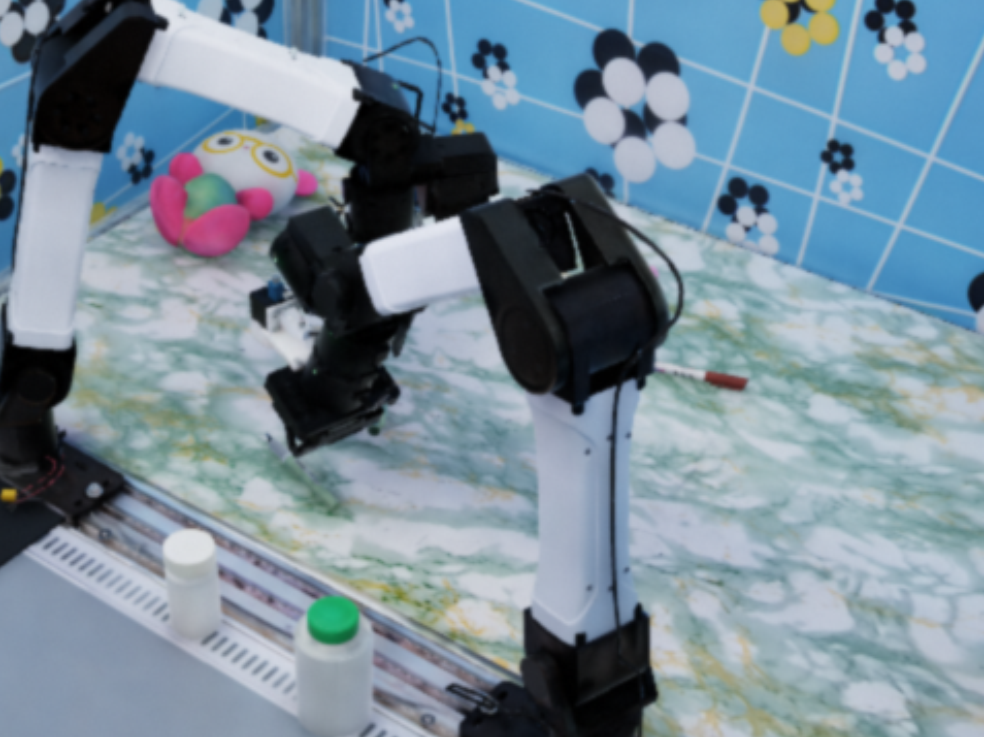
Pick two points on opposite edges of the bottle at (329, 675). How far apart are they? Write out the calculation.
Actual size ~ 5.9 cm
Edge pixels: (295, 677), (373, 674)
Apparent size = sqrt((373 - 295)**2 + (677 - 674)**2) = 78 px
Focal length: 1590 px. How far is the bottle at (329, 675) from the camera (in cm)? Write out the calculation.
Distance = focal length * actual size / apparent size = 1590 * 5.9 / 78 = 120.3 cm
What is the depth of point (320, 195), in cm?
186.0
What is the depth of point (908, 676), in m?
1.294
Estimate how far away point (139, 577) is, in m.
1.366
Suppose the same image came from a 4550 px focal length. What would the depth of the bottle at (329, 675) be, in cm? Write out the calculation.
Distance = focal length * actual size / apparent size = 4550 * 5.9 / 78 = 344.2 cm
